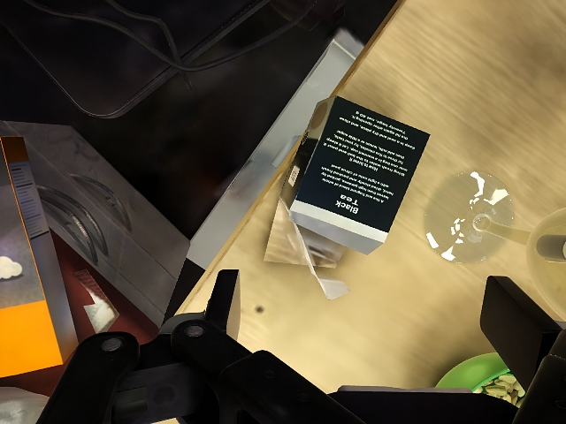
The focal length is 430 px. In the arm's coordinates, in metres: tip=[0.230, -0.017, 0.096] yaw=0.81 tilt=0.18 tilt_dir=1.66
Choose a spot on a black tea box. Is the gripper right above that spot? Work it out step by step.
Black tea box: pixel (336, 194)
Where the gripper would land: (300, 221)
Gap right in the picture ~ 0.022 m
Gap up in the picture ~ 0.019 m
Picture right, in the arm's axes = (cos(yaw), sin(yaw)) = (cos(0.81), sin(0.81)) = (0.689, 0.724)
Picture up, in the arm's axes = (-sin(yaw), cos(yaw)) = (-0.724, 0.689)
Move = gap right * picture right + gap up * picture up = 0.022 * (0.689, 0.724) + 0.019 * (-0.724, 0.689) = (0.001, 0.029) m
New position = tip + move = (0.230, -0.017) + (0.001, 0.029) = (0.231, 0.012) m
Length of the move = sqrt(0.001**2 + 0.029**2) = 0.029 m
Lined up (within 0.02 m)? 0.029 >= 0.02, so no
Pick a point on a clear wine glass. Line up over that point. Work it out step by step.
Clear wine glass: pixel (470, 220)
Where the gripper would land: (300, 221)
Gap right in the picture ~ 0.145 m
Gap up in the picture ~ -0.007 m
Picture right, in the arm's axes = (cos(yaw), sin(yaw)) = (cos(0.81), sin(0.81)) = (0.689, 0.724)
Picture up, in the arm's axes = (-sin(yaw), cos(yaw)) = (-0.724, 0.689)
Move = gap right * picture right + gap up * picture up = 0.145 * (0.689, 0.724) + (-0.007) * (-0.724, 0.689) = (0.105, 0.100) m
New position = tip + move = (0.230, -0.017) + (0.105, 0.100) = (0.335, 0.083) m
Length of the move = sqrt(0.105**2 + 0.100**2) = 0.145 m
Already lined up (within 0.02 m)? 0.145 >= 0.02, so no
